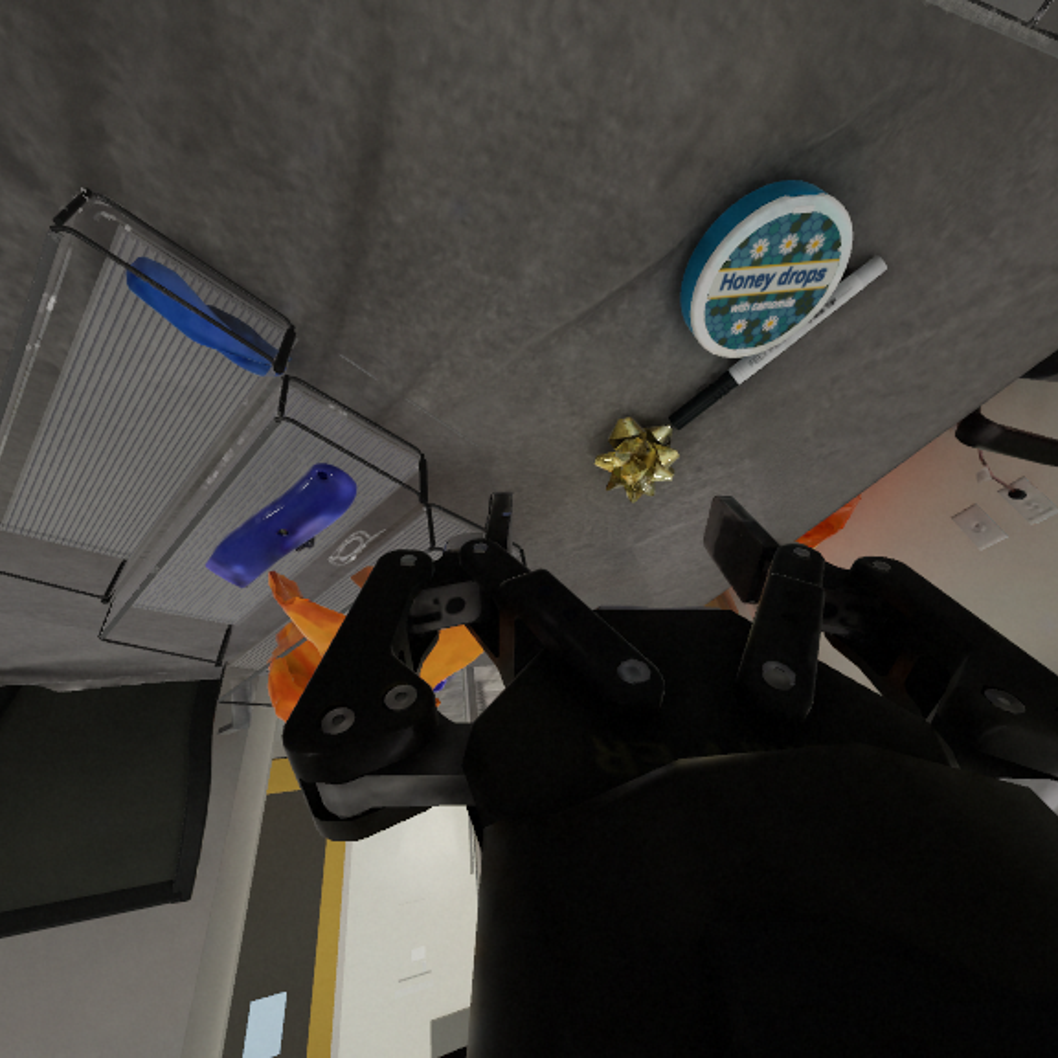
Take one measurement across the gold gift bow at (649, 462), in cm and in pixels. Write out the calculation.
True size ≈ 5.1 cm
Endpoints: (610, 443), (674, 475)
Size in pixels = √((674 − 610)² + (475 − 443)²) = 72 px
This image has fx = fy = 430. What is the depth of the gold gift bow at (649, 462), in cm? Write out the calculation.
Distance = focal length × true size / size in pixels = 430 × 5.1 / 72 = 30.5 cm
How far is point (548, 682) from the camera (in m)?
0.081
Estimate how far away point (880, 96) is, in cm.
17.2
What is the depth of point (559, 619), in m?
0.086
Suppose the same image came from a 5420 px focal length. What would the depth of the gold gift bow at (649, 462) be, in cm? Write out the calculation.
Distance = focal length × true size / size in pixels = 5420 × 5.1 / 72 = 383.9 cm
